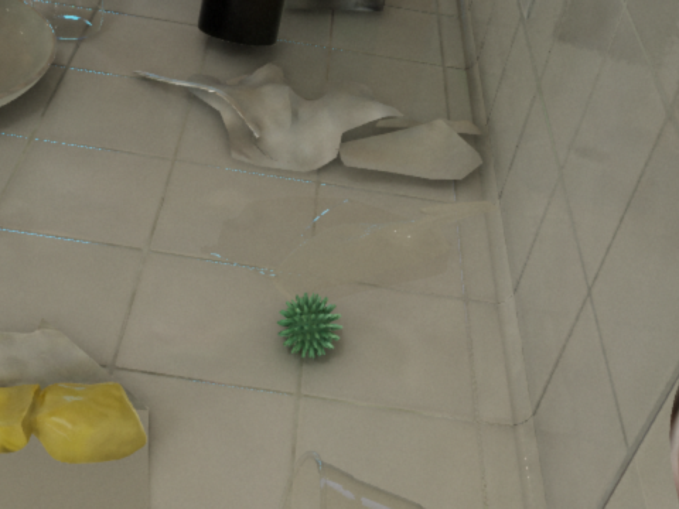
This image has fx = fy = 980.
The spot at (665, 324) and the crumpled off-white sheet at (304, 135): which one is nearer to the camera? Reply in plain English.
The spot at (665, 324) is in front.
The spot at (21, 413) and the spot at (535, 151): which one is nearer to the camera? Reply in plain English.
The spot at (21, 413) is in front.
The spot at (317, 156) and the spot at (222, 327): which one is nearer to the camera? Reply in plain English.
The spot at (222, 327) is in front.
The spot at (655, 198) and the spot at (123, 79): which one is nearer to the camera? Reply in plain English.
The spot at (655, 198) is in front.
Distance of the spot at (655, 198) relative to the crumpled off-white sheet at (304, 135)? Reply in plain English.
Roughly 37.4cm in a straight line.
